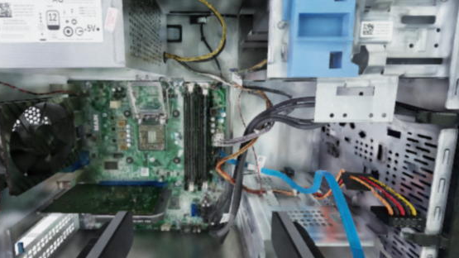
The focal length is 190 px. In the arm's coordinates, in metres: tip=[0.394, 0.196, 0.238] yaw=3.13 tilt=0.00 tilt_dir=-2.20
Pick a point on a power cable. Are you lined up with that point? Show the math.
Power cable: at (394, 214)
Where the gripper would land: (205, 143)
Gap right in the image ≈ 0.127 m
Gap up in the image ≈ -0.002 m
Image right, in the arm's axes = (cos(yaw), sin(yaw)) = (cos(3.13), sin(3.13)) = (-1.000, 0.012)
Image up, in the arm's axes = (-sin(yaw), cos(yaw)) = (-0.012, -1.000)
Move = gap right × image right + gap up × image up = 0.127 × (-1.000, 0.012) + (-0.002) × (-0.012, -1.000) = (-0.127, 0.004) m
New position = tip + move = (0.394, 0.196) + (-0.127, 0.004) = (0.267, 0.200) m
Length of the move = √((-0.127)² + 0.004²) = 0.127 m
Lined up (within 0.02 m)? 0.127 ≥ 0.02, so no
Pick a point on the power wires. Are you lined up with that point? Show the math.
Power wires: at (251, 136)
Where the gripper would land: (205, 143)
Gap right in the image ≈ 0.058 m
Gap up in the image ≈ 0.018 m
Image right, in the arm's axes = (cos(yaw), sin(yaw)) = (cos(3.13), sin(3.13)) = (-1.000, 0.012)
Image up, in the arm's axes = (-sin(yaw), cos(yaw)) = (-0.012, -1.000)
Move = gap right × image right + gap up × image up = 0.058 × (-1.000, 0.012) + 0.018 × (-0.012, -1.000) = (-0.058, -0.017) m
New position = tip + move = (0.394, 0.196) + (-0.058, -0.017) = (0.336, 0.179) m
Length of the move = √((-0.058)² + (-0.017)²) = 0.060 m
Lined up (within 0.02 m)? 0.060 ≥ 0.02, so no
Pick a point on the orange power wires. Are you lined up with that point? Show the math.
Orange power wires: at (249, 145)
Where the gripper would land: (205, 143)
Gap right in the image ≈ 0.057 m
Gap up in the image ≈ 0.005 m
Image right, in the arm's axes = (cos(yaw), sin(yaw)) = (cos(3.13), sin(3.13)) = (-1.000, 0.012)
Image up, in the arm's axes = (-sin(yaw), cos(yaw)) = (-0.012, -1.000)
Move = gap right × image right + gap up × image up = 0.057 × (-1.000, 0.012) + 0.005 × (-0.012, -1.000) = (-0.057, -0.004) m
New position = tip + move = (0.394, 0.196) + (-0.057, -0.004) = (0.337, 0.192) m
Length of the move = √((-0.057)² + (-0.004)²) = 0.057 m
Lined up (within 0.02 m)? 0.057 ≥ 0.02, so no
